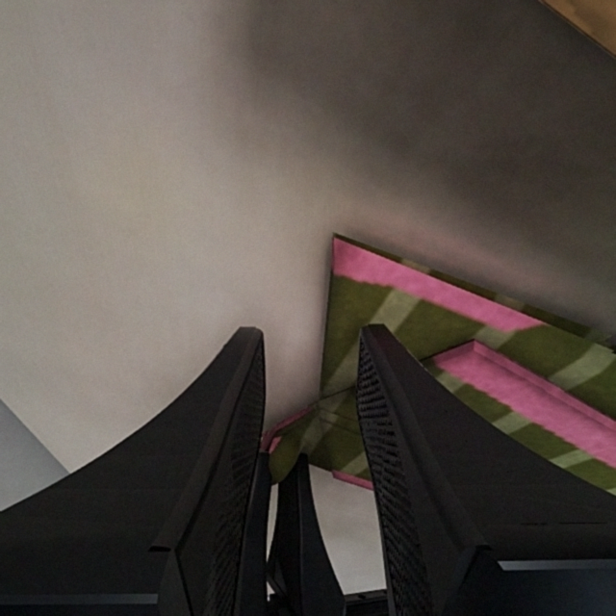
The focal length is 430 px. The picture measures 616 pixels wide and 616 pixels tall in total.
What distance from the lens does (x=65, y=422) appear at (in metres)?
0.337

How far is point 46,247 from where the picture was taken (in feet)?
0.514

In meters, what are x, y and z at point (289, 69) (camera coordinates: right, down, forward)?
(-0.004, -0.047, 0.085)

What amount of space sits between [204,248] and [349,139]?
61mm

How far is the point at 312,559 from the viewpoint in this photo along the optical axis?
0.652 feet

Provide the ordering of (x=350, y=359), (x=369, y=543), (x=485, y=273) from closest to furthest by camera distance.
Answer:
(x=485, y=273), (x=350, y=359), (x=369, y=543)

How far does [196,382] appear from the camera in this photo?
0.257 feet

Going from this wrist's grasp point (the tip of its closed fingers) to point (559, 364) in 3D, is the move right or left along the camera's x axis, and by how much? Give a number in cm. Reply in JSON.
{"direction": "right", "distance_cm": 6.6}

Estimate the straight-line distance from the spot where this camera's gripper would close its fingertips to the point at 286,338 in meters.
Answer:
0.049

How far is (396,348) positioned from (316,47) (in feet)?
0.199

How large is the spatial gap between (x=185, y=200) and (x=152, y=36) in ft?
0.135

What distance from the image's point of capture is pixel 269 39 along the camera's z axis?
81 mm

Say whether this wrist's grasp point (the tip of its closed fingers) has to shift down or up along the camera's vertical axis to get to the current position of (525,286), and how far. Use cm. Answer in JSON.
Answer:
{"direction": "up", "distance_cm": 2.0}

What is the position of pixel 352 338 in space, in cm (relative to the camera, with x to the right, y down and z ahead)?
(1.4, 0.9, 13.0)

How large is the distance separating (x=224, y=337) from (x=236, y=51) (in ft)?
0.353

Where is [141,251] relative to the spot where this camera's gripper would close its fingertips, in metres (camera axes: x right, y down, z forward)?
(-0.057, -0.033, 0.032)

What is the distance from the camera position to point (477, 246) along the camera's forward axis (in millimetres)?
104

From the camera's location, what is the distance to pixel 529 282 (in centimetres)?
10.8

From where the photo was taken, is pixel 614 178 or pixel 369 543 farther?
pixel 369 543

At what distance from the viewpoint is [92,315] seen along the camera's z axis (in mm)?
187

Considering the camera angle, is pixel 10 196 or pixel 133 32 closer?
pixel 133 32

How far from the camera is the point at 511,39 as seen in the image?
0.233 feet

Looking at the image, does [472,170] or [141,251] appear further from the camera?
[141,251]

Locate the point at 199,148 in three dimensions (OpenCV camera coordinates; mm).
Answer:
(-27, -39, 105)

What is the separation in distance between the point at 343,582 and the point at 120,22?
0.646 meters

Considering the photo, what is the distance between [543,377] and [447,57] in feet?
0.284

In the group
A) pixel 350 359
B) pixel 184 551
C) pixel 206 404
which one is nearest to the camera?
pixel 184 551
